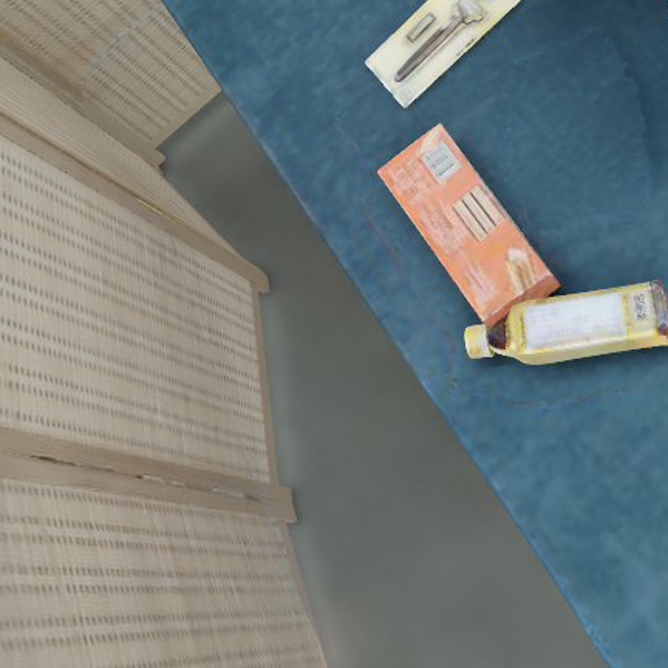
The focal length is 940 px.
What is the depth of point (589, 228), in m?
1.01
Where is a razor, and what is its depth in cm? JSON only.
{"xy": [427, 53], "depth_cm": 113.5}
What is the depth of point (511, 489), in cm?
97.6
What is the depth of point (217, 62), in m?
1.28
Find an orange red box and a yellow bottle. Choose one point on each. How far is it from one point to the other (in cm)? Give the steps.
Orange red box: at (455, 215), depth ≈ 102.4 cm
Yellow bottle: at (585, 313), depth ≈ 92.9 cm
Offset across the image ≈ 16.0 cm
Depth offset = 102.4 − 92.9 = 9.5 cm
Total distance = √(offset across the image² + depth offset²) = √(16.0² + 9.5²) = 18.6 cm
